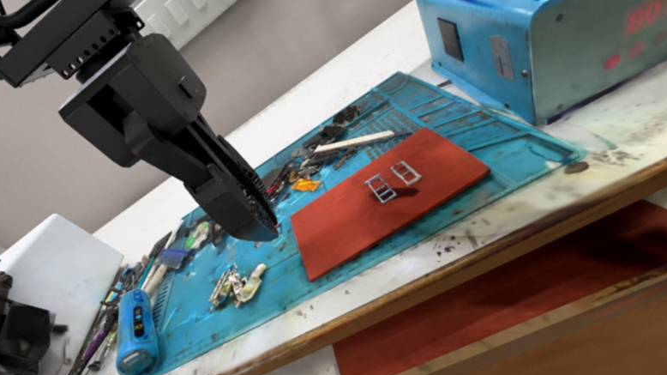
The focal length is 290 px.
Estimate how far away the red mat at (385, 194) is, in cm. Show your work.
Physical size: about 17.5 cm
Endpoints: (300, 250), (461, 147)
Apparent size = sqrt((461 - 300)^2 + (250 - 147)^2) = 191 px
Depth = focal length * physical size / apparent size = 290 * 17.5 / 191 = 26.6 cm
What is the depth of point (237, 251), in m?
0.356
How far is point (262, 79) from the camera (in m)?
0.667
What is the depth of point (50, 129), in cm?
66.1
